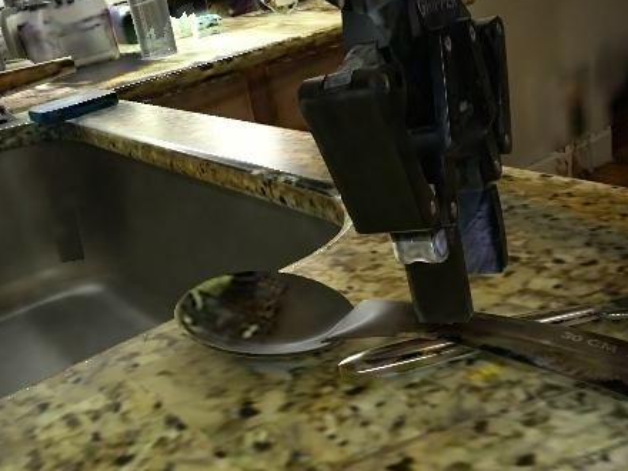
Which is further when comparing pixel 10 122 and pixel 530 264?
pixel 10 122

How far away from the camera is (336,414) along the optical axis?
298 mm

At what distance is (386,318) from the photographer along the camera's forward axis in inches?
12.43

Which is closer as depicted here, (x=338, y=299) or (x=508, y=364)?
(x=508, y=364)

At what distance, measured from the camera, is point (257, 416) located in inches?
12.06

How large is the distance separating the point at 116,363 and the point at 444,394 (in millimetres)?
164

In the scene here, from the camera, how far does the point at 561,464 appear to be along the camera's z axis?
0.250 metres

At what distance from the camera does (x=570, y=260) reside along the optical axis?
1.263 feet

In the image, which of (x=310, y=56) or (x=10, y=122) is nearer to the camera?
(x=10, y=122)

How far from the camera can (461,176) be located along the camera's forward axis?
31.3cm

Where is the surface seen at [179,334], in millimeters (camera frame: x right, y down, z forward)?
(-69, 51, 384)

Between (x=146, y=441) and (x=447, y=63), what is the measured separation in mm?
188

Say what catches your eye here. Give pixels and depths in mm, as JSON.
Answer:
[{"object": "serving spoon", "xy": [291, 309], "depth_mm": 373}, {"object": "dark blue slab", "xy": [54, 114], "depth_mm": 992}]

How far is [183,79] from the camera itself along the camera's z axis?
1262 mm

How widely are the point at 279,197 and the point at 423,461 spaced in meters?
0.378

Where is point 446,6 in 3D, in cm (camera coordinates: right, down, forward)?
(4.8, -8.4, 27.6)

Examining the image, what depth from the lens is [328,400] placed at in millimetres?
308

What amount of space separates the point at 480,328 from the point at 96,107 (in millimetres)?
847
